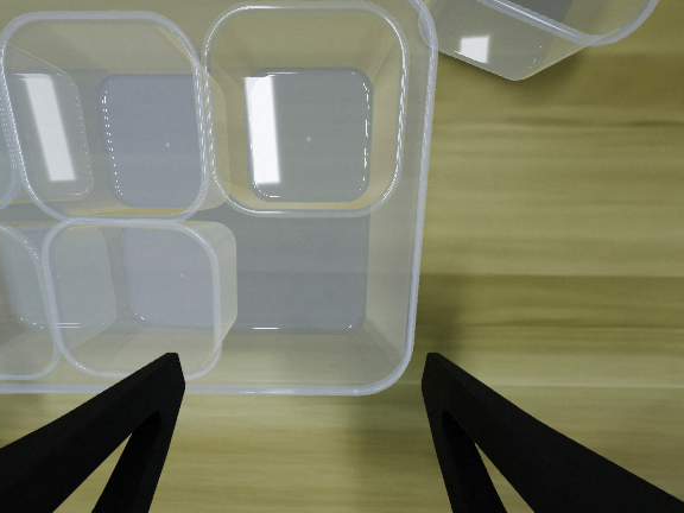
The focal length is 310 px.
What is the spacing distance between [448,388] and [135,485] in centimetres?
7.5

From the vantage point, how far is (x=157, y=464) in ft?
0.24

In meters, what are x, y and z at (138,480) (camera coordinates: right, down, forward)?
(-0.047, 0.052, 0.065)

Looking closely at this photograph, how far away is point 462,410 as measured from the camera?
7.0 cm

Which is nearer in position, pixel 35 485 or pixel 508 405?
pixel 35 485

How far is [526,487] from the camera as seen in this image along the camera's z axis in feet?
0.17

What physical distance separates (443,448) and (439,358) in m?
0.02

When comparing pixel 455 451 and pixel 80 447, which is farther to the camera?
pixel 455 451

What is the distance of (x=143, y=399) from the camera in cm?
6.6

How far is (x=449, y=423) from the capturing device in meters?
0.08

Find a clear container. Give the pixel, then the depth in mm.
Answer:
(118,81), 175 mm

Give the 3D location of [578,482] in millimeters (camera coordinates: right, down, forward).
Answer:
(31, 31, 44)

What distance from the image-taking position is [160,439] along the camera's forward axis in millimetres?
73

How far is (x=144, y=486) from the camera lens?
0.218 ft

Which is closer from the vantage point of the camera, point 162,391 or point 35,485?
point 35,485

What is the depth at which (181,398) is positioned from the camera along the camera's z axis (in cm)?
8.5

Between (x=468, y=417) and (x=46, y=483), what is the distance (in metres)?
0.08

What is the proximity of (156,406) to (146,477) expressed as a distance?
1.5cm
